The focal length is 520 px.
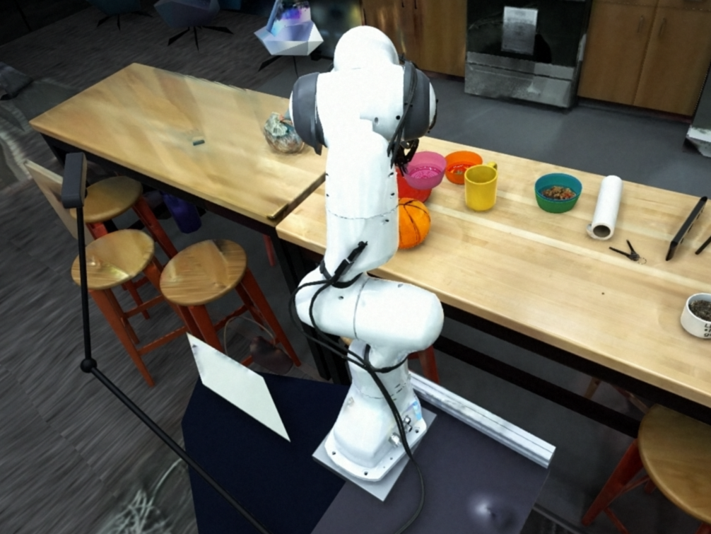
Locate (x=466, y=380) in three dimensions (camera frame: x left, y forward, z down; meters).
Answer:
(-0.461, 2.183, 0.474)

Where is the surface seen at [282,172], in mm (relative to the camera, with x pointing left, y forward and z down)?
(244, 1750, -316)

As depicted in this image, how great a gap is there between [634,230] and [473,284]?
436mm

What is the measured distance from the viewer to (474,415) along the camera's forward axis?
1052 millimetres

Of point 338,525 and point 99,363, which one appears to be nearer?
point 338,525

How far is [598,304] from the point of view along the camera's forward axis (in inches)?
46.26

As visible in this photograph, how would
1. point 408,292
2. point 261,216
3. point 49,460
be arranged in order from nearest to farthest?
point 408,292
point 261,216
point 49,460

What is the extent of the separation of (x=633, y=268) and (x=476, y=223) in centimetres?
39.9

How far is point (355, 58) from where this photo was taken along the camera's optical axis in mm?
798

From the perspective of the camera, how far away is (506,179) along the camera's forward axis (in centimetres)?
154.1

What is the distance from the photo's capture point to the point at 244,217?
5.655ft

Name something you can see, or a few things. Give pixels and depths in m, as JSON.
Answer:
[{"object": "pink bowl", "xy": [430, 163], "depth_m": 1.420}, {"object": "white pot", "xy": [687, 318], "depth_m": 1.073}, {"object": "white roll", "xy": [614, 187], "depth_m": 1.364}, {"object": "stool", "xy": [203, 261], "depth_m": 1.977}, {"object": "yellow cup", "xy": [478, 187], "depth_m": 1.392}]

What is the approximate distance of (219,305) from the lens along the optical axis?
2.678 metres

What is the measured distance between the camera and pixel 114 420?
2277 mm

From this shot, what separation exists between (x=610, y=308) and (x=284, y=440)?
2.552 feet

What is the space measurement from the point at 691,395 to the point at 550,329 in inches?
11.18

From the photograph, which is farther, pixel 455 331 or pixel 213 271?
pixel 455 331

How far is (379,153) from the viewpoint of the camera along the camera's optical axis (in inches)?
28.07
